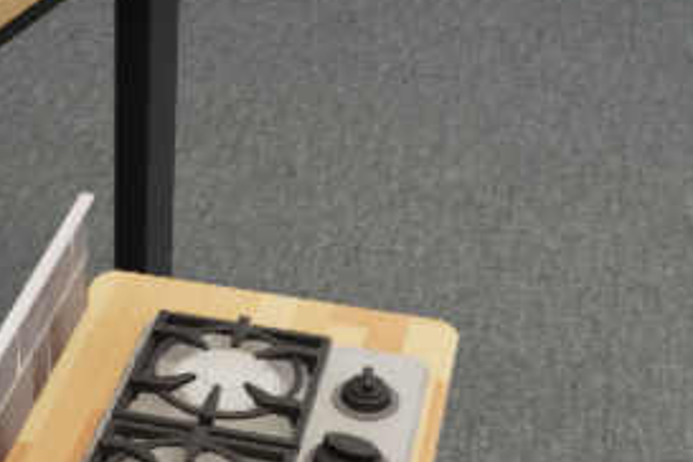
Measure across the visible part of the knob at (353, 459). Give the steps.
True size ≈ 4.7 cm
Edge pixels: (312, 459), (382, 459)
Size in the image = 382 - 312 = 70 px
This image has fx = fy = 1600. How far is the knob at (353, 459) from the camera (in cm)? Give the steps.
Depth = focal length × true size / size in the image = 1600 × 4.7 / 70 = 107.4 cm
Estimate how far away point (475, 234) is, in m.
2.343
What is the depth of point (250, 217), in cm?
237.7
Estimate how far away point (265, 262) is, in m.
2.278
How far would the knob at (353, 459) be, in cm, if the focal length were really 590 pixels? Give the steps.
Depth = focal length × true size / size in the image = 590 × 4.7 / 70 = 39.6 cm
